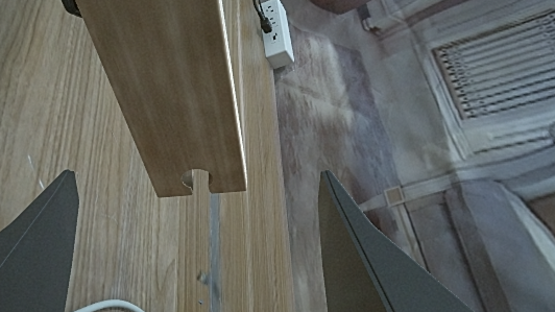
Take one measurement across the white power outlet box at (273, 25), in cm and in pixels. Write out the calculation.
True size ≈ 14.5 cm
Opposite edges: (269, 0), (281, 66)
Apparent size = √((281 - 269)² + (66 - 0)²) = 67 px
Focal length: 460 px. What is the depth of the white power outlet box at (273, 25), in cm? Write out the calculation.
Depth = focal length · true size / apparent size = 460 · 14.5 / 67 = 99.6 cm
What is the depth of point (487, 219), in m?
0.604
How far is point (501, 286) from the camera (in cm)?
56.3
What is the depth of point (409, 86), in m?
0.752
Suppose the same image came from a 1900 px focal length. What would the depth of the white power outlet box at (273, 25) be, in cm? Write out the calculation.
Depth = focal length · true size / apparent size = 1900 · 14.5 / 67 = 411.2 cm
